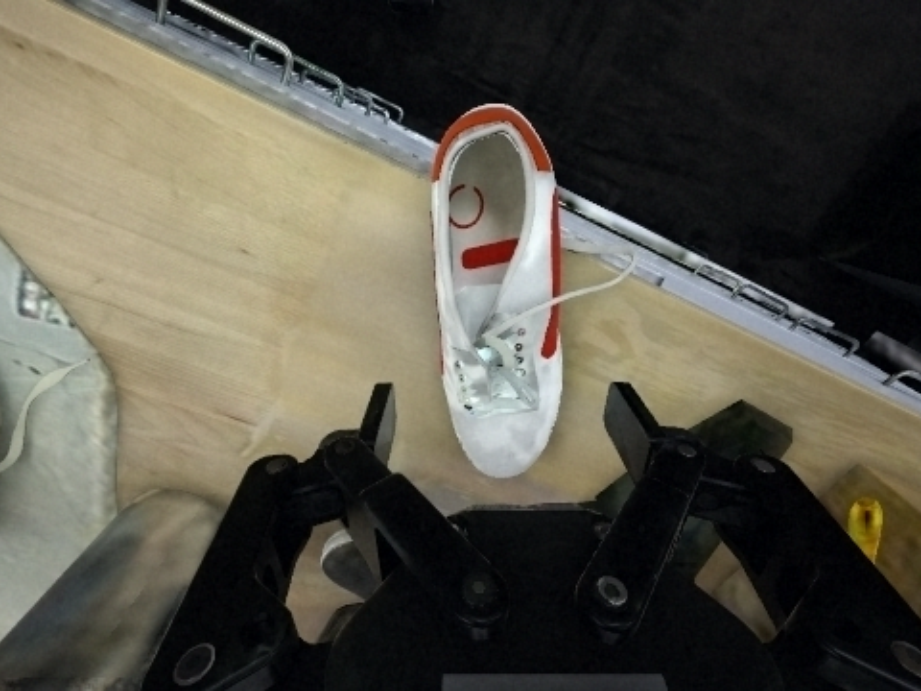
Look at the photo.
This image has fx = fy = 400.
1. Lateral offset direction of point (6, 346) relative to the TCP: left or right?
The side of the gripper that point (6, 346) is on is the left.
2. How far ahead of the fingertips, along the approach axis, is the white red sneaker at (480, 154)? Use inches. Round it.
The axial distance from the jaws to the white red sneaker at (480, 154) is 4 inches.
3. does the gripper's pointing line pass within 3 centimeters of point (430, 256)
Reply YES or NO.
NO
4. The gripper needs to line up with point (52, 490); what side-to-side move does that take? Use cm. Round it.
Lining my fingers up with point (52, 490) takes a sideways move of 38 centimeters to the left.
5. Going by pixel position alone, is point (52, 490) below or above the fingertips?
Point (52, 490) appears below the fingertips in the frame.
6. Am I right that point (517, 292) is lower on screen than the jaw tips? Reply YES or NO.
NO.
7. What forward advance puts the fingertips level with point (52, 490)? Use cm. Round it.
Counting only the direction the gripper points, point (52, 490) is ahead of the jaw tips by 11 centimeters.
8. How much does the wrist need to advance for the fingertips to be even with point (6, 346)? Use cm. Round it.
For the fingertips to be even with point (6, 346), the arm must advance 11 centimeters.
